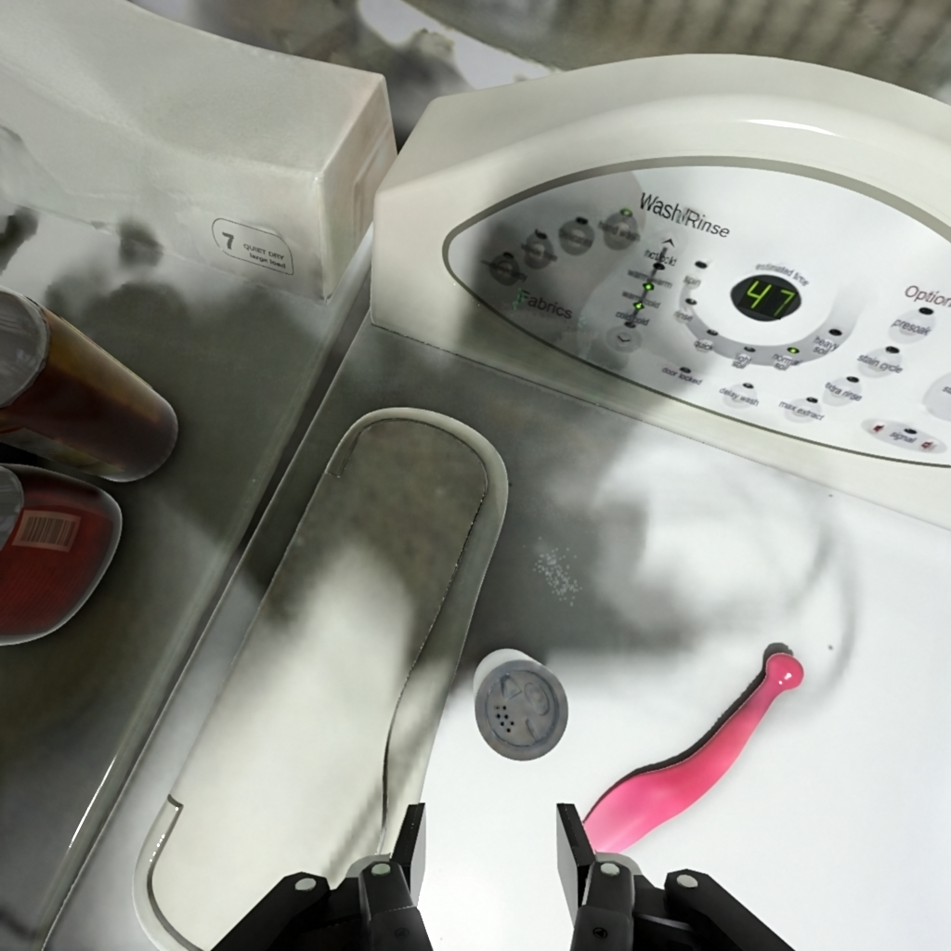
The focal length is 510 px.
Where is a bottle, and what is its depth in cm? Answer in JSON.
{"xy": [45, 365], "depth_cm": 23.8}
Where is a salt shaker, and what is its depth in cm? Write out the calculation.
Position in the image: (514, 705)
Opposite edges: (521, 651), (521, 761)
Size in pixels = 761 - 651 = 110 px
Physical size ~ 5.2 cm
Depth = focal length * physical size / size in pixels = 510 * 5.2 / 110 = 24.1 cm
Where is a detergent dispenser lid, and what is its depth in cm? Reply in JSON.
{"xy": [321, 767], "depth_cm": 28.1}
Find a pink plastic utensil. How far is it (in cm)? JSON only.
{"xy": [637, 806], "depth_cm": 28.5}
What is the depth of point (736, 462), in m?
0.347
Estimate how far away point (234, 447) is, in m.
0.351
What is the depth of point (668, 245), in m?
0.270
